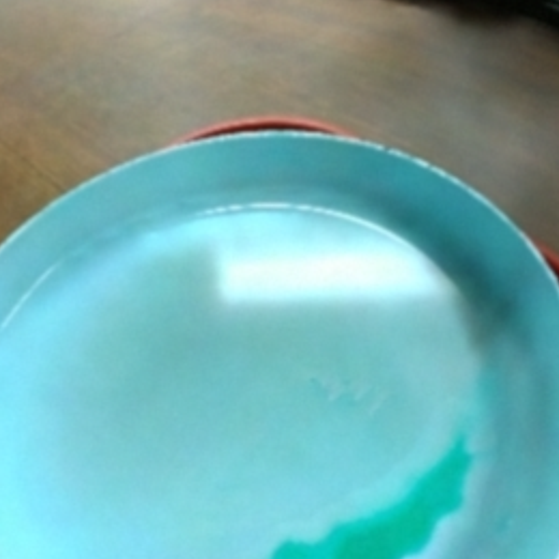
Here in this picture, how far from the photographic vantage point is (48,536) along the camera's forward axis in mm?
133

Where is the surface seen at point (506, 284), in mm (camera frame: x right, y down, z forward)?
(65, 0, 159)

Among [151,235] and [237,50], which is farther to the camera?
[237,50]

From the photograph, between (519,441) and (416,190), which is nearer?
(519,441)

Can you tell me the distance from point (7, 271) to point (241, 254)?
79 millimetres

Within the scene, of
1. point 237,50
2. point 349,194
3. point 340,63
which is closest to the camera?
point 349,194

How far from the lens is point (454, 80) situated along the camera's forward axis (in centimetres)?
25.5

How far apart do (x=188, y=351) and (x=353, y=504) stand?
0.214ft

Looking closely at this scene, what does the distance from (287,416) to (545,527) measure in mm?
70

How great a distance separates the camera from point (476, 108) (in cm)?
23.9

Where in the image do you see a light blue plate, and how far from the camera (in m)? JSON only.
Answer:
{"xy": [112, 540], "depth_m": 0.131}

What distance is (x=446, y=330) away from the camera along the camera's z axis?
0.525 feet

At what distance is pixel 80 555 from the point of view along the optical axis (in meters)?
0.13

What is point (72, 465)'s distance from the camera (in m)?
0.15

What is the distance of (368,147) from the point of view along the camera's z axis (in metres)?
0.19

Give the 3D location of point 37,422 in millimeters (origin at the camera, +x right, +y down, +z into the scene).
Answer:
(-70, 41, 156)

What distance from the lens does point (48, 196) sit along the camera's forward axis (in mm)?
239

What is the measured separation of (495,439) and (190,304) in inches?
3.82
